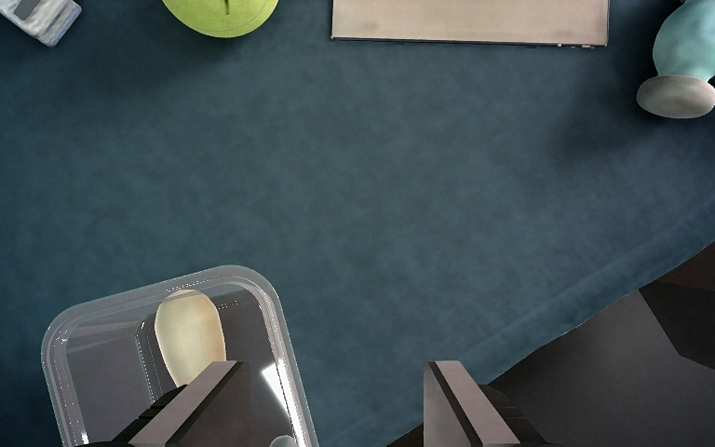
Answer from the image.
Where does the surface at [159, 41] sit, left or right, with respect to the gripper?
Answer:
From what I can see, left.
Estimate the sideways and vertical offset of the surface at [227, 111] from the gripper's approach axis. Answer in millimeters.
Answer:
Move 71 millimeters to the left and 101 millimeters up.
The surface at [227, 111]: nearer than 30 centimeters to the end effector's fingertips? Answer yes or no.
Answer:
Yes
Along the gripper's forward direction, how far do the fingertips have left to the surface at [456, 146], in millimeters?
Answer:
About 170 millimeters.
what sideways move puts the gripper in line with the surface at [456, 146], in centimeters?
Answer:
It comes to 6.2 centimeters to the right.
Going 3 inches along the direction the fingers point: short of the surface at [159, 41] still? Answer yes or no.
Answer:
Yes
